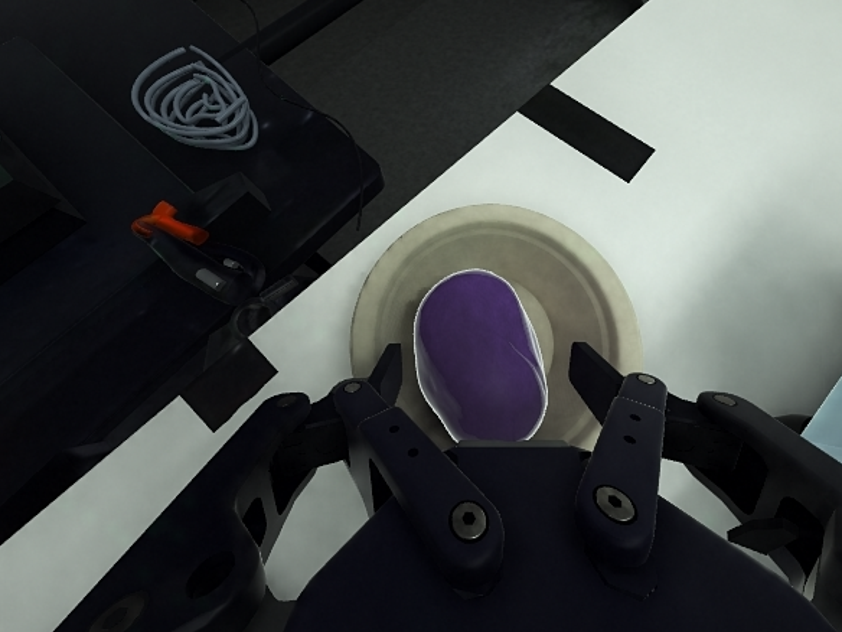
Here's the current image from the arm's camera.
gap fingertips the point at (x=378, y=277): 70 millimeters
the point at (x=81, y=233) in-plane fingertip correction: 336 millimeters left, 59 millimeters up
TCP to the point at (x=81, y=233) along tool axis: 102 millimeters
